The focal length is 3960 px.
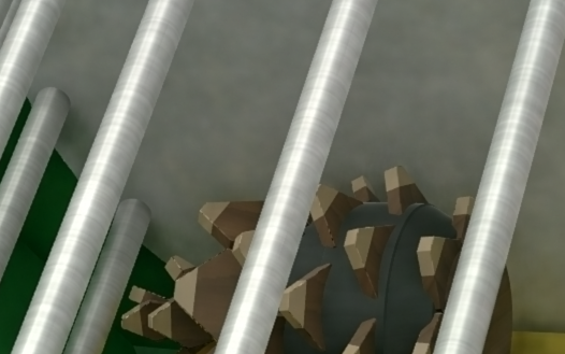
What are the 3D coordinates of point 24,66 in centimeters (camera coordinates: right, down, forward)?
(-3.1, -1.3, 47.3)

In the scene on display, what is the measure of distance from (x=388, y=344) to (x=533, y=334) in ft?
0.16

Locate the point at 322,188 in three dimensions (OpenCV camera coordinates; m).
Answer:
(0.006, 0.002, 0.541)

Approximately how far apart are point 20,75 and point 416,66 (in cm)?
9.1

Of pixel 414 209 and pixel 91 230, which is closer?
pixel 91 230

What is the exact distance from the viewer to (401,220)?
539 mm

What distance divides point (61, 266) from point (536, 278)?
0.503 feet

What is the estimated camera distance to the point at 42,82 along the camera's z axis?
56.5 centimetres

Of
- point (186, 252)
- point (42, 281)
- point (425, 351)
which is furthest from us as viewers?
point (186, 252)

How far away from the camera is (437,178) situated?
1.840ft

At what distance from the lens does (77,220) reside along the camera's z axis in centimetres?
43.4

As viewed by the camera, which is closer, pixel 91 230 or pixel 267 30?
pixel 91 230

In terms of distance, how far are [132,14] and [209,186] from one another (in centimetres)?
3.2

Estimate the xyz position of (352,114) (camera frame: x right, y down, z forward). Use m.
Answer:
(0.010, -0.009, 0.557)

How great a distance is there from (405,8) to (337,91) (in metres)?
0.10

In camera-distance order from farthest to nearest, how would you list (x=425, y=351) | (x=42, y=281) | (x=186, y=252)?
(x=186, y=252)
(x=425, y=351)
(x=42, y=281)

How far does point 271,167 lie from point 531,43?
111mm

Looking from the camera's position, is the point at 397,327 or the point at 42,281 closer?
the point at 42,281

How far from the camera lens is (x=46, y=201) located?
58.7cm

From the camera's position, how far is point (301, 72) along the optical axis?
55.4cm

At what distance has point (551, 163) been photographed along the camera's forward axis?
1.819 ft

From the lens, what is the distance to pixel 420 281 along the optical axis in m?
0.53

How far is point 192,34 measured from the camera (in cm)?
55.4
